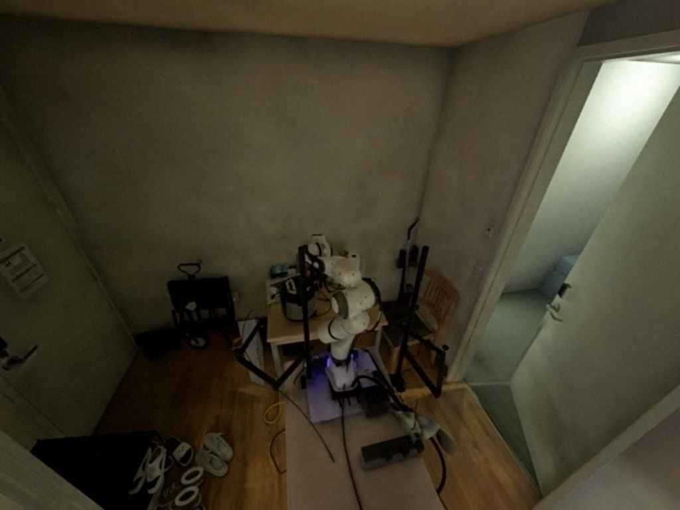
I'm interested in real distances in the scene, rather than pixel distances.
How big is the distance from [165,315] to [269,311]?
133.1 cm

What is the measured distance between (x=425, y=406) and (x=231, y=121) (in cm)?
275.2

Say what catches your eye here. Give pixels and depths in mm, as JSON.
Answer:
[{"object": "black folding wagon", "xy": [197, 292], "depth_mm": 2388}, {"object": "wooden chair", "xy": [423, 327], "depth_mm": 2332}, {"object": "power strip", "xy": [402, 447], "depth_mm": 1114}]

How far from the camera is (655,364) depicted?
112.5 cm

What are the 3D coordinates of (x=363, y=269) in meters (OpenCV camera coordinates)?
(0.208, 0.126, 2.258)

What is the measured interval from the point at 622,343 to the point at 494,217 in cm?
90.0

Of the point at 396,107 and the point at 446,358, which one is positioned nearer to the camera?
the point at 396,107

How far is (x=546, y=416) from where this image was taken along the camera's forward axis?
1.776m

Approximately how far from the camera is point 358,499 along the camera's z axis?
103.7 centimetres

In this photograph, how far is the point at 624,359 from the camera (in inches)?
50.15

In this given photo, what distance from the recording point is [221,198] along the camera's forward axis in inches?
84.01

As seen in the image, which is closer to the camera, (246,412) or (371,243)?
(246,412)

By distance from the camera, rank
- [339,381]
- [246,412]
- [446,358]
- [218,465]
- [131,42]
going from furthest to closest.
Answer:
1. [446,358]
2. [246,412]
3. [218,465]
4. [131,42]
5. [339,381]

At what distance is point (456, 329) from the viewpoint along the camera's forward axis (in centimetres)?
220.1

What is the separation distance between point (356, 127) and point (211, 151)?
3.757 feet

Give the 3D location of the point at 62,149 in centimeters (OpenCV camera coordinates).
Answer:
(-190.3, -72.1, 175.6)

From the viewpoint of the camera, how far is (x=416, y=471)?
3.709 feet

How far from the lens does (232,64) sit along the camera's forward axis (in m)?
1.716
